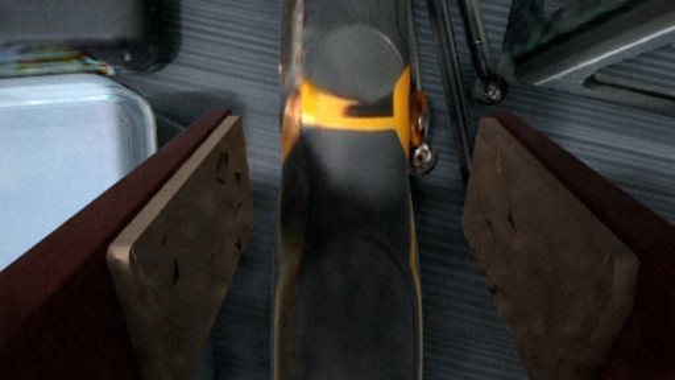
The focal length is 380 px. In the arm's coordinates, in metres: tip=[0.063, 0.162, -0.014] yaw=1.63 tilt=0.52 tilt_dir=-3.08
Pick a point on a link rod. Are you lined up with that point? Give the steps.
Link rod: at (483, 89)
Going straight down, the gripper lands at: (356, 176)
Offset right in the image: about 0.036 m
Offset up in the image: about 0.027 m
Image right, in the arm's axes = (cos(yaw), sin(yaw)) = (cos(1.63), sin(1.63)) = (-0.059, 0.998)
Image up, in the arm's axes = (-sin(yaw), cos(yaw)) = (-0.998, -0.059)
Move = offset right * image right + offset up * image up = 0.036 * (-0.059, 0.998) + 0.027 * (-0.998, -0.059) = (-0.029, 0.034) m
New position = tip + move = (0.063, 0.162) + (-0.029, 0.034) = (0.034, 0.196) m
Length of the move = sqrt((-0.029)^2 + 0.034^2) = 0.045 m
Lined up (within 0.02 m)? 0.045 >= 0.02, so no
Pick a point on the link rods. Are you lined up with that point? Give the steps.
Link rods: at (462, 120)
Going straight down, the gripper lands at: (356, 176)
Offset right in the image: about 0.029 m
Offset up in the image: about 0.017 m
Image right, in the arm's axes = (cos(yaw), sin(yaw)) = (cos(1.63), sin(1.63)) = (-0.059, 0.998)
Image up, in the arm's axes = (-sin(yaw), cos(yaw)) = (-0.998, -0.059)
Move = offset right * image right + offset up * image up = 0.029 * (-0.059, 0.998) + 0.017 * (-0.998, -0.059) = (-0.019, 0.028) m
New position = tip + move = (0.063, 0.162) + (-0.019, 0.028) = (0.044, 0.190) m
Length of the move = sqrt((-0.019)^2 + 0.028^2) = 0.034 m
Lined up (within 0.02 m)? 0.034 >= 0.02, so no
